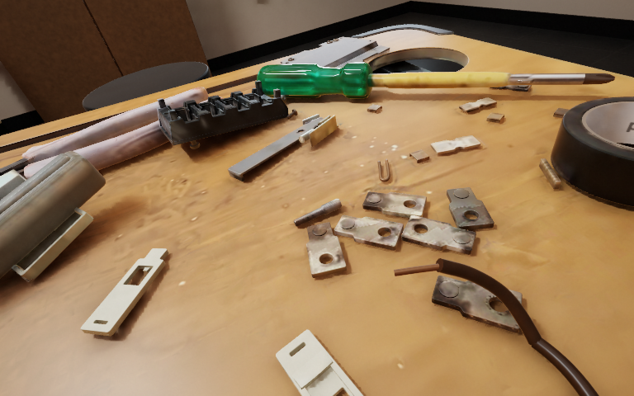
Query: Work out how far the cream flat strip @ (120, 304) is from the camera's viewpoint. Use meters. Round it. Answer in JSON.
Result: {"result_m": 0.12}
Query: Does pixel (517, 177) fall at a range of less than 0.08 m from the camera? Answer in JSON.
Result: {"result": false}
Query: Is the dark brown wire @ (536, 342) nearer the camera than the green screwdriver @ (360, 83), or is it the reverse? Answer in JSON.
Result: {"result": "dark brown wire"}
Query: is the black ribbed block @ (210, 117) closer than 0.5 m to the camera
Answer in JSON.
Result: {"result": true}
